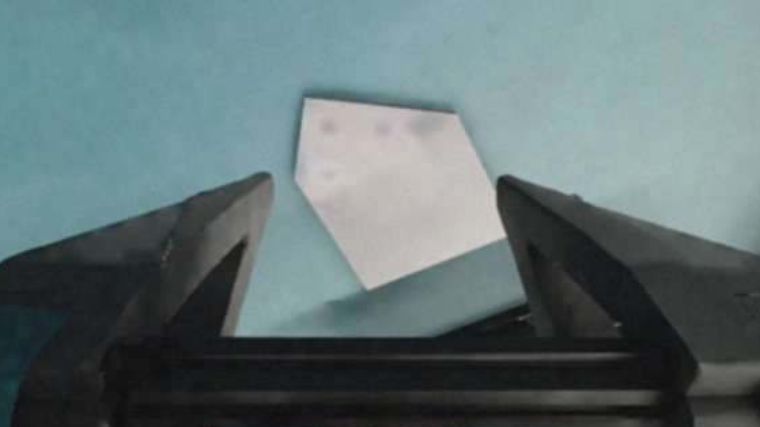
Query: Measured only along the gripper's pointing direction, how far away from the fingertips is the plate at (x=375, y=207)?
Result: 5.0cm
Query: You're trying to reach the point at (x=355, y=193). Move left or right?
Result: Left
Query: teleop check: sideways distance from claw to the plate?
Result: Left 0.2cm
